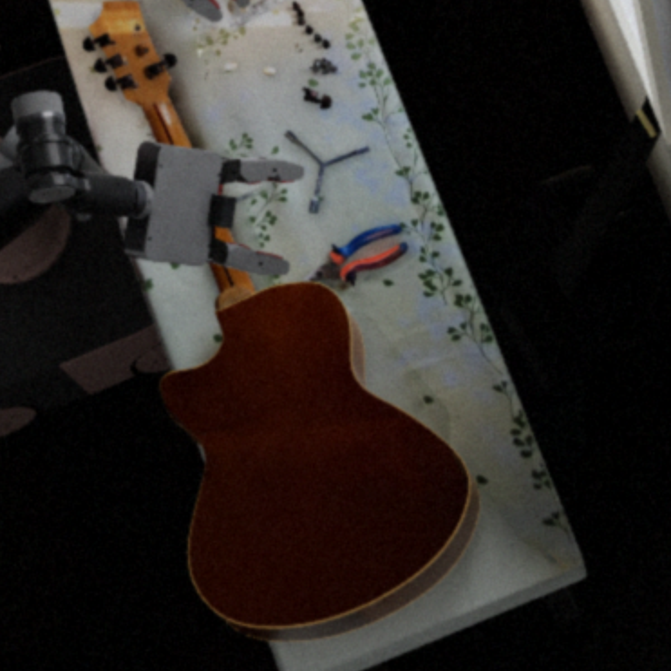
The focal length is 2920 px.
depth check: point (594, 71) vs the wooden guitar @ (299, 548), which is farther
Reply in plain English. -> Point (594, 71), I'd say.
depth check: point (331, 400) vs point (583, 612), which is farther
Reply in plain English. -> Point (583, 612), I'd say.
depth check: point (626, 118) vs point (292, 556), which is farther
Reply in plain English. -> Point (626, 118), I'd say.
